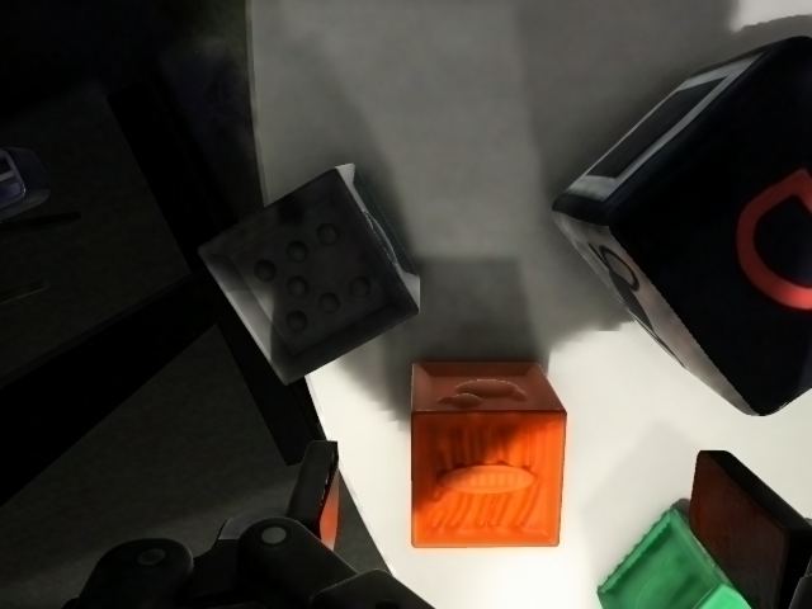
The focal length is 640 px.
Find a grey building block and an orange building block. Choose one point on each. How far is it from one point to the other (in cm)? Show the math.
Grey building block: pixel (331, 291), depth ~ 21.3 cm
Orange building block: pixel (506, 415), depth ~ 21.9 cm
Gap across the image ~ 7.3 cm
Depth gap = 21.9 - 21.3 = 0.6 cm
Total distance = sqrt(gap across the image**2 + depth gap**2) = sqrt(7.3**2 + 0.6**2) = 7.3 cm
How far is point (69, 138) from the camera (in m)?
0.970
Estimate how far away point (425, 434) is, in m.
0.223
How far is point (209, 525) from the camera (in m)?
1.129
